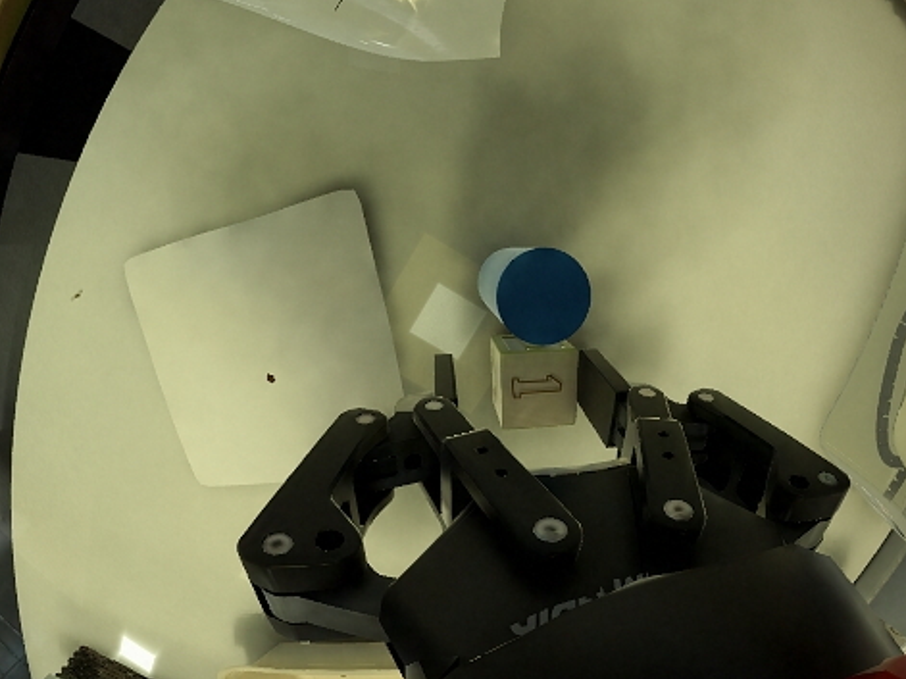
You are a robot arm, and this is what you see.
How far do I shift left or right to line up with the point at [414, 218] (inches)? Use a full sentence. Taken left-right from the claw, the point at [414, 218] is located 1.5 in to the left.
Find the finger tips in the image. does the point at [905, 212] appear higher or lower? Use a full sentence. In the image, the point at [905, 212] appears higher than the finger tips.
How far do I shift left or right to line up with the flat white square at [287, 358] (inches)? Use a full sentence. Taken left-right from the claw, the flat white square is located 3.8 in to the left.
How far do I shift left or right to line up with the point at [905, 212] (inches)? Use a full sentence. Taken left-right from the claw, the point at [905, 212] is located 11.2 in to the right.
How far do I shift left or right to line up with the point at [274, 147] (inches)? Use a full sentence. Taken left-right from the claw, the point at [274, 147] is located 3.9 in to the left.
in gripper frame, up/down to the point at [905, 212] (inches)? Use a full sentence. The end-effector-frame vertical offset from the gripper line to the point at [905, 212] comes out to 3.6 in up.
